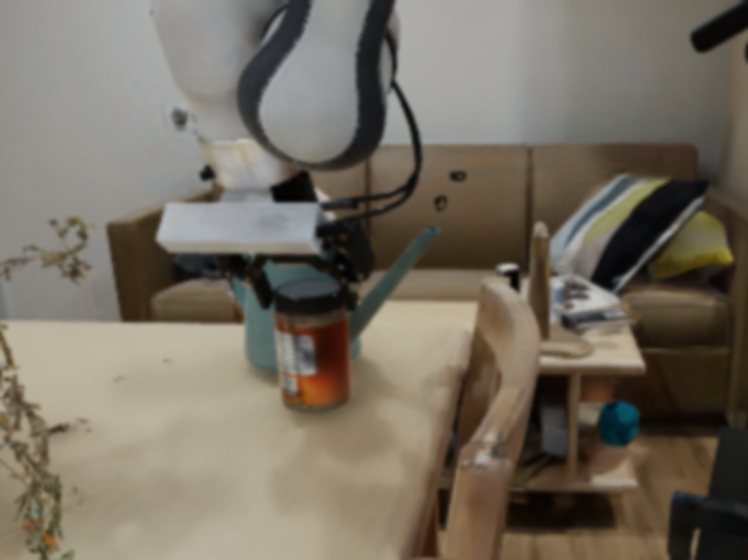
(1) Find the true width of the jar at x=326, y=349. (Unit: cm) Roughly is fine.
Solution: 7 cm.
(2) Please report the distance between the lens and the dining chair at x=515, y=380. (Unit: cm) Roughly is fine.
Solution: 61 cm.
